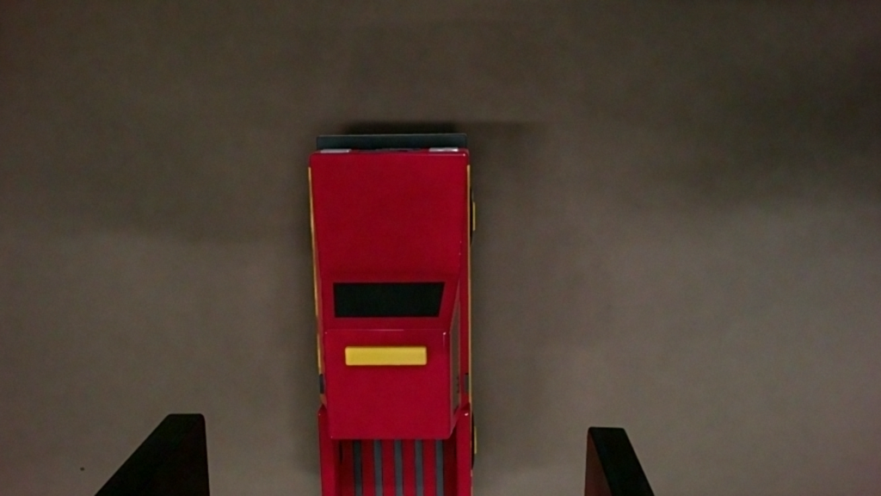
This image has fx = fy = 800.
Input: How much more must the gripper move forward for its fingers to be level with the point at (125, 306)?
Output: 3.5 in.
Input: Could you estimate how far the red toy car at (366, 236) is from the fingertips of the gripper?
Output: 2.9 in.
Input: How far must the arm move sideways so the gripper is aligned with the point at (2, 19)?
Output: Left 4.9 in.
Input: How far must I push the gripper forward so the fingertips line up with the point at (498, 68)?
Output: 3.6 in.
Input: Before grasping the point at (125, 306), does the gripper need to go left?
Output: Yes.
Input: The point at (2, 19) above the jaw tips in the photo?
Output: Yes.
